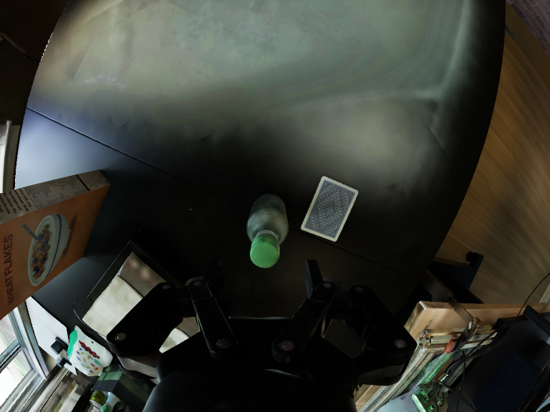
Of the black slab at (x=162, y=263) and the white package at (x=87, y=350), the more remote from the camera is the white package.
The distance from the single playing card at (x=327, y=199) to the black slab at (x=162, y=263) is 11 inches.
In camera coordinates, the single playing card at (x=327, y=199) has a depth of 14 inches.
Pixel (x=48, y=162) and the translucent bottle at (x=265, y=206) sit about 19 inches from each other.
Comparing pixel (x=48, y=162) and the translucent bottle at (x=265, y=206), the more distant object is pixel (x=48, y=162).
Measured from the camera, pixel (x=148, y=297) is 4 inches away.
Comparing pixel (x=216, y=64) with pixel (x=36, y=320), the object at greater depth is pixel (x=36, y=320).
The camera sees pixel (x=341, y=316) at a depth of 5 inches.
